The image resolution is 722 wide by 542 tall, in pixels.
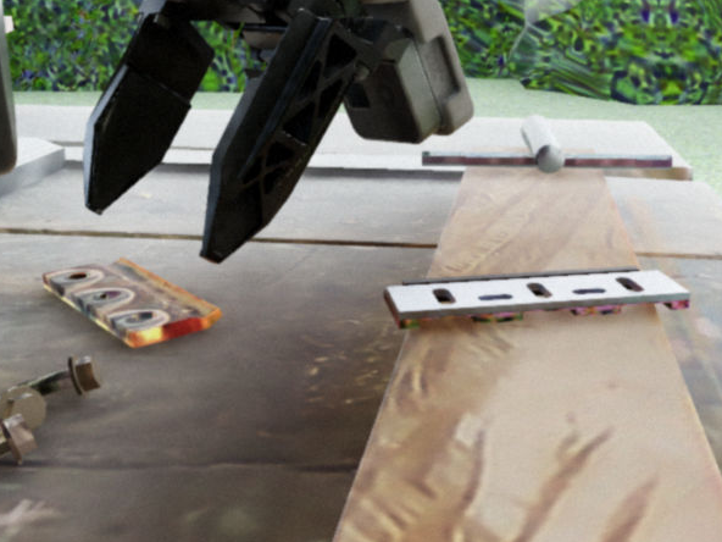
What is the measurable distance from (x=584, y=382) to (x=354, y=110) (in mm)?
205

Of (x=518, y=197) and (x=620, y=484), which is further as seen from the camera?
(x=518, y=197)

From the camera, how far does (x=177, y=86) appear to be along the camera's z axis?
0.355 m

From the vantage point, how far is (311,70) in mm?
274

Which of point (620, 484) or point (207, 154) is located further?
point (207, 154)

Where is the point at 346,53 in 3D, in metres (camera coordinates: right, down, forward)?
(-0.004, -0.066, 0.280)

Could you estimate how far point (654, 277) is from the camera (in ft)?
0.784

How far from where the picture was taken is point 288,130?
0.278 meters

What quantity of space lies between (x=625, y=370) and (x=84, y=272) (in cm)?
20.8

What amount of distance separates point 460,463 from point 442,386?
0.104 ft

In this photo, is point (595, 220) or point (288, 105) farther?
point (595, 220)

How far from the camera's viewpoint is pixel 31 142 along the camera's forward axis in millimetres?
548

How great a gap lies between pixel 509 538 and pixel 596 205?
22.0 cm

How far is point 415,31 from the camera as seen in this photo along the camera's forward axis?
0.333 metres

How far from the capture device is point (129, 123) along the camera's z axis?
342mm

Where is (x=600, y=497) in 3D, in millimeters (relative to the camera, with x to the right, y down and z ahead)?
(39, 37, 146)

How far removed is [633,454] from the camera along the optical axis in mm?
159
